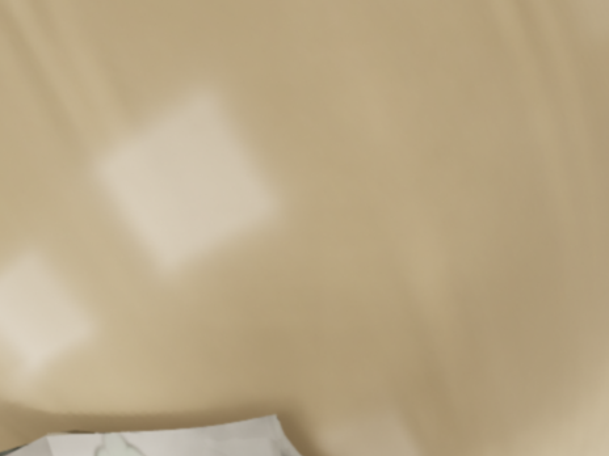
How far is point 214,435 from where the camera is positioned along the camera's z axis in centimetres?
7.8

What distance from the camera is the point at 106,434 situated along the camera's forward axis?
78 millimetres

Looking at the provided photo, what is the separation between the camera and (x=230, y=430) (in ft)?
0.255

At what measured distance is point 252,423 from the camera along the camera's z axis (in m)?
0.078

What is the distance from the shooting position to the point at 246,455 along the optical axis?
0.260ft

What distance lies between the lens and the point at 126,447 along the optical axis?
77mm

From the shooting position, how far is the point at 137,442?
77 millimetres
